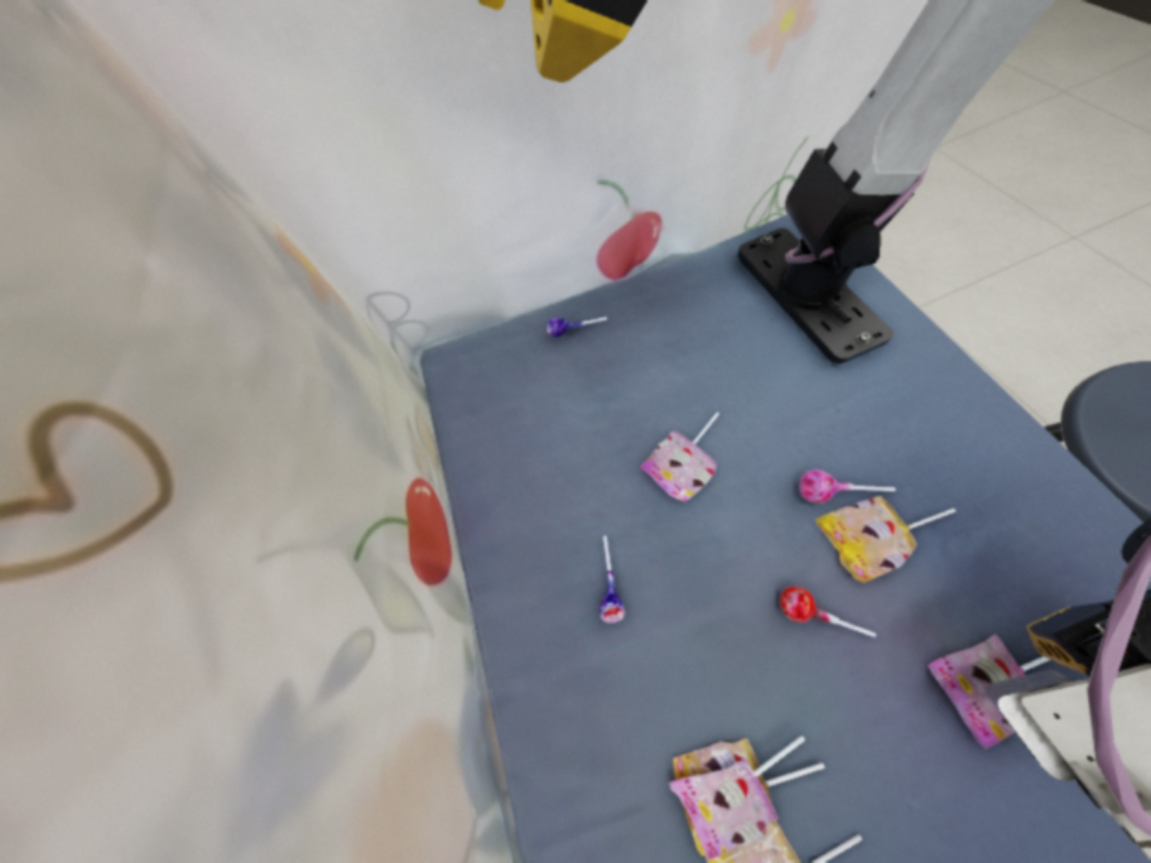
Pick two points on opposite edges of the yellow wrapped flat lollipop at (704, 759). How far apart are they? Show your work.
Physical span ≈ 6.3 cm
Endpoints: (674, 763), (755, 754)
Apparent span = √((755 − 674)² + (763 − 754)²) = 81 px
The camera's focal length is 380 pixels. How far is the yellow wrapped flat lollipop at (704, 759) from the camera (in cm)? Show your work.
Depth = focal length × physical span ÷ apparent span = 380 × 6.3 ÷ 81 = 29.6 cm
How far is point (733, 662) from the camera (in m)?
0.33
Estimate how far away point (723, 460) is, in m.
0.40
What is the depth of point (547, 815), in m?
0.30
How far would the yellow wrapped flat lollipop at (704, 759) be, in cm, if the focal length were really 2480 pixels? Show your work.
Depth = focal length × physical span ÷ apparent span = 2480 × 6.3 ÷ 81 = 192.9 cm
